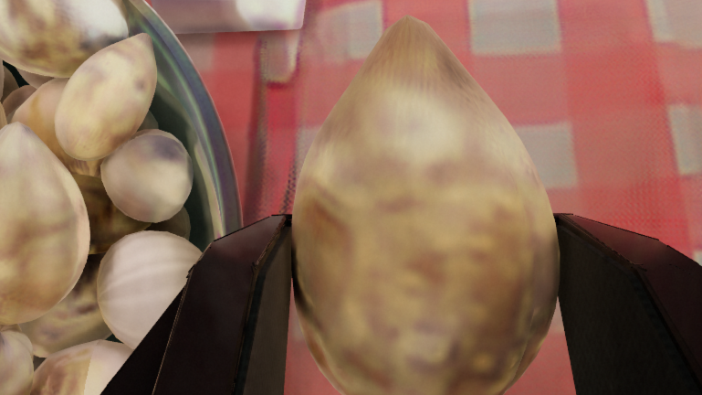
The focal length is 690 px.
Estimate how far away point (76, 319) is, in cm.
20.1
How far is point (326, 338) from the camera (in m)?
0.096
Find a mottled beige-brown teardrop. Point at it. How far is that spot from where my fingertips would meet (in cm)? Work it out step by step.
Where the fingertips would meet: at (419, 226), depth: about 10.8 cm
Mottled beige-brown teardrop: at (397, 256), depth: about 8.7 cm
Forward = object depth - fingertip depth = 8.7 - 10.8 = -2.1 cm
Right of the fingertips: about -0.5 cm
Down from the fingertips: about 0.4 cm
Distance = sqrt(forward^2 + right^2 + down^2) = sqrt((-2.1)^2 + (-0.5)^2 + 0.4^2) = 2.2 cm
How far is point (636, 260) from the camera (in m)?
0.079
